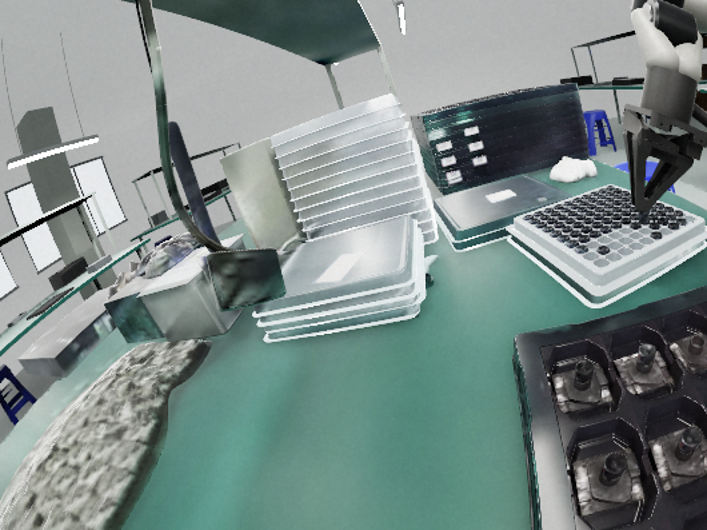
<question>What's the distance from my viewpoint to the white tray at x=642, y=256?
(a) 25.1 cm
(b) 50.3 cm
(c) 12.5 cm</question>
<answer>a</answer>
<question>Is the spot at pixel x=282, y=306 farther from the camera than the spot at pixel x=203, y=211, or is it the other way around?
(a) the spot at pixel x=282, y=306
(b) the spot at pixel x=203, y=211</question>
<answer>b</answer>
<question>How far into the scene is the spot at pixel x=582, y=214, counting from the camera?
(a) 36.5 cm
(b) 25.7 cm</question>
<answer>a</answer>
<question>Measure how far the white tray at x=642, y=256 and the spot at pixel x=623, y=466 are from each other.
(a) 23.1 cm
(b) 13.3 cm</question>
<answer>a</answer>
